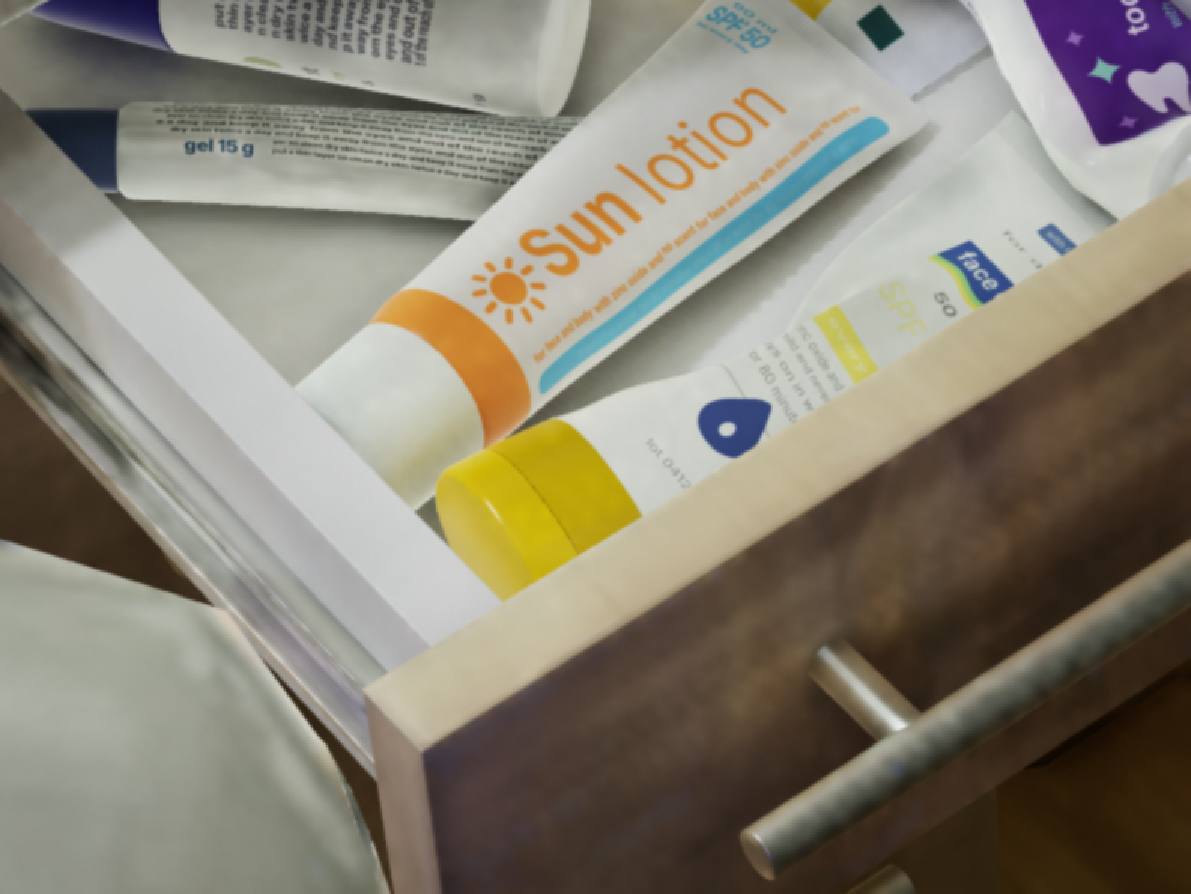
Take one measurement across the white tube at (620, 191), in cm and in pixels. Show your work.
Real size ≈ 4.2 cm
Edges: (566, 135), (708, 282)
Size in the image = √((708 - 566)² + (282 - 135)²) = 204 px
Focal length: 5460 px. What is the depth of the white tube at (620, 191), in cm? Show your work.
Depth = focal length × real size / size in the image = 5460 × 4.2 / 204 = 112.4 cm
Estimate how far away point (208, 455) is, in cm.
103.5
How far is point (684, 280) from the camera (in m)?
1.09
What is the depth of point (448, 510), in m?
1.04
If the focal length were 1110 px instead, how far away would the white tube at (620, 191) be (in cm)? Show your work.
Depth = focal length × real size / size in the image = 1110 × 4.2 / 204 = 22.9 cm
